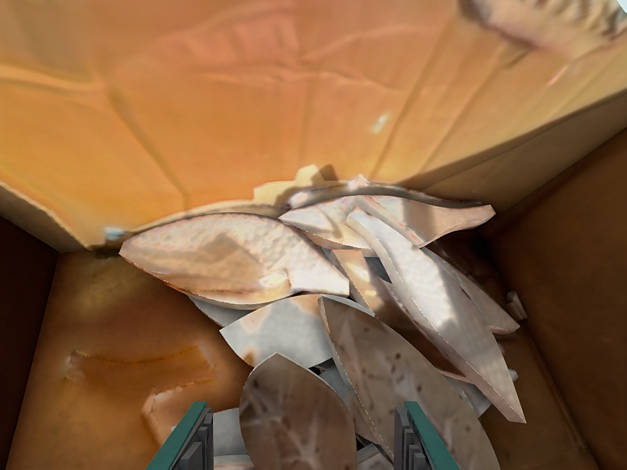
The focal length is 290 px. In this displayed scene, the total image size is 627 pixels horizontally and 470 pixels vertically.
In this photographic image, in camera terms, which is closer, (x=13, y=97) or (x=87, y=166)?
(x=13, y=97)

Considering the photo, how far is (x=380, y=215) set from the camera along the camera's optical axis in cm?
16.7

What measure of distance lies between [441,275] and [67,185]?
0.17m

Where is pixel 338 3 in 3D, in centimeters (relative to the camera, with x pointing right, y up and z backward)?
(0.8, 6.9, -8.7)

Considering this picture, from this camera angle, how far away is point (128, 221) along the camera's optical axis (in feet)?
0.51

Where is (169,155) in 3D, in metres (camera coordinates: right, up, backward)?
(-0.058, 0.032, -0.117)

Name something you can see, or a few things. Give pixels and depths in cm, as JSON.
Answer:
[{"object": "brown leaf", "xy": [312, 416], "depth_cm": 11.1}, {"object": "small scrap", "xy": [514, 310], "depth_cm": 17.8}, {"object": "white leaf-shaped scrap", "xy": [448, 300], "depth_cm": 13.6}]

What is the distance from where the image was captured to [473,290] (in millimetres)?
174

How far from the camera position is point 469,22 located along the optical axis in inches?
3.76

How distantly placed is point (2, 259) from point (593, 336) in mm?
278

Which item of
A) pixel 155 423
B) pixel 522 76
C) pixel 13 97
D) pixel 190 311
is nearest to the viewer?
pixel 13 97

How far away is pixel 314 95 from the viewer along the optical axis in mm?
115

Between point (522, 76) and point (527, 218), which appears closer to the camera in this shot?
point (522, 76)

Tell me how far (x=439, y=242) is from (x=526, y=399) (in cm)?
9.9

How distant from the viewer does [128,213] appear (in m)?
0.15

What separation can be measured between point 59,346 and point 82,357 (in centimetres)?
1.3

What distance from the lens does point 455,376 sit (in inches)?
5.35

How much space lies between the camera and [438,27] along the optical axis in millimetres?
97
